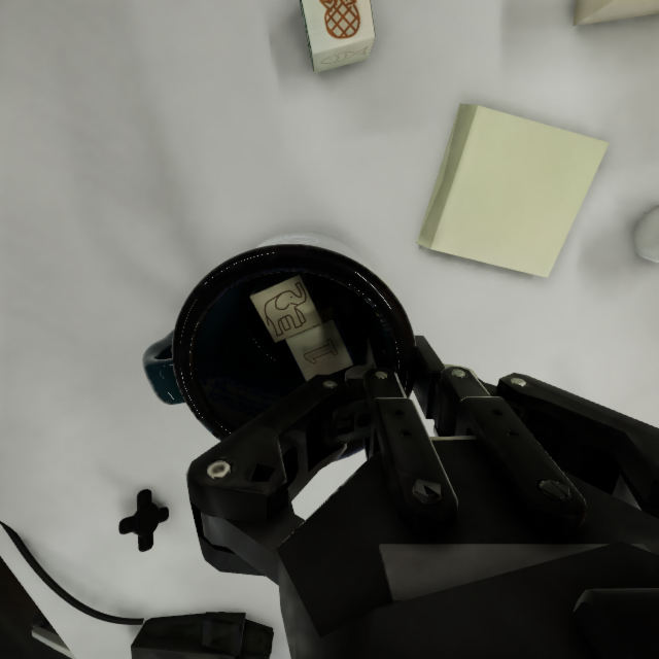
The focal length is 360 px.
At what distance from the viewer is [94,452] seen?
28.1 cm

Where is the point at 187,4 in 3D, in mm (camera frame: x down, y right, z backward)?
(-162, -71, -178)

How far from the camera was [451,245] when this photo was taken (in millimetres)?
214

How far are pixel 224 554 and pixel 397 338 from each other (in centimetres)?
9.4

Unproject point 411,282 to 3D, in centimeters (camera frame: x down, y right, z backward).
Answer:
(-3.0, 5.3, -23.3)

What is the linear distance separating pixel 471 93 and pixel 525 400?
0.17 meters

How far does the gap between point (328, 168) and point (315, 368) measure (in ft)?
0.38

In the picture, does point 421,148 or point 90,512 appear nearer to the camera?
point 421,148

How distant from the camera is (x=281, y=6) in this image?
0.18m

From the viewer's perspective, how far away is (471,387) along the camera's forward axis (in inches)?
4.58

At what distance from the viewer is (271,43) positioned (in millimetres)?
185

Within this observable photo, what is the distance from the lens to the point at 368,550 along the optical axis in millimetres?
65

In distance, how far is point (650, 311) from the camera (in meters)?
0.24

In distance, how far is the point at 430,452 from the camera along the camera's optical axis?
8.2cm

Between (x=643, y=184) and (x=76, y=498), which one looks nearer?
(x=643, y=184)

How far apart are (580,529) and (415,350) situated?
8.6 cm

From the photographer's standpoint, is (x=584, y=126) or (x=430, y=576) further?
(x=584, y=126)
